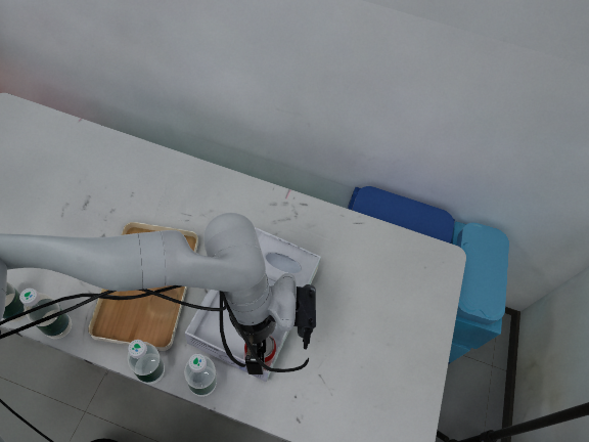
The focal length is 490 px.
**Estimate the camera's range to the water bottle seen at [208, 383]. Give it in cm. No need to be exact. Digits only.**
94

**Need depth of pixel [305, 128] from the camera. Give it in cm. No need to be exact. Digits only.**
133

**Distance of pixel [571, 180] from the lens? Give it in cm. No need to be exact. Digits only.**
118

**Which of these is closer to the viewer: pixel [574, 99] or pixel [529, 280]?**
pixel [574, 99]

